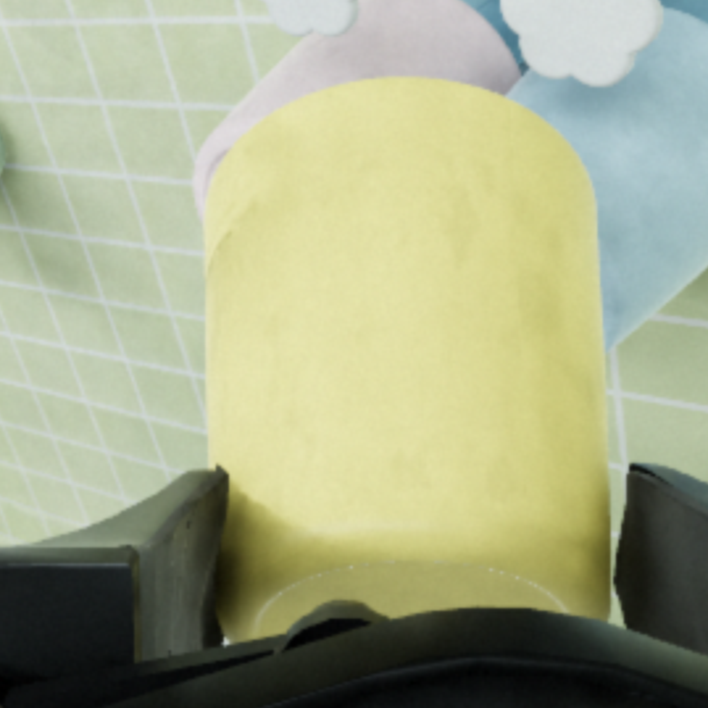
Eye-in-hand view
From the spot at pixel (435,109), how far is the spot at pixel (454,293), in cm? -> around 3.7 cm
Of the spot at pixel (232,469) and the spot at pixel (161,125), which has the smaller depth? -> the spot at pixel (232,469)
Let me know the depth of the spot at pixel (454,293). I need it in cm. -> around 16.2 cm
Is the spot at pixel (435,109) more in the foreground than the spot at pixel (198,427)? Write 1 for yes and 0 for no. -> 1
Need depth of the spot at pixel (359,88) from the camera. I need it in cm. -> around 18.5 cm
